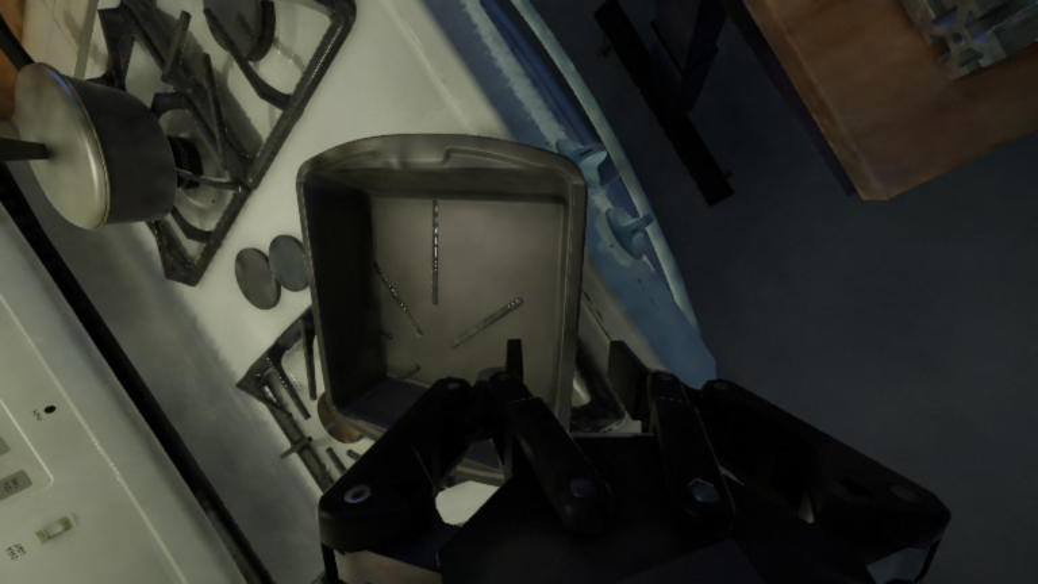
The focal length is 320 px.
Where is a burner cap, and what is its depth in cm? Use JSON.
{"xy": [260, 295], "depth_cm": 40.6}
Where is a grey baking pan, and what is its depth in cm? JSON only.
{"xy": [383, 192], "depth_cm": 26.5}
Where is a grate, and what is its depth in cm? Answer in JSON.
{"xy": [175, 262], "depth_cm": 44.4}
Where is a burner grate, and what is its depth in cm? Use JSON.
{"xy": [175, 57], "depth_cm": 33.0}
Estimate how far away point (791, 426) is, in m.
0.096
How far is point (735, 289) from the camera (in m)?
1.007
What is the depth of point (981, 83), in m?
0.195
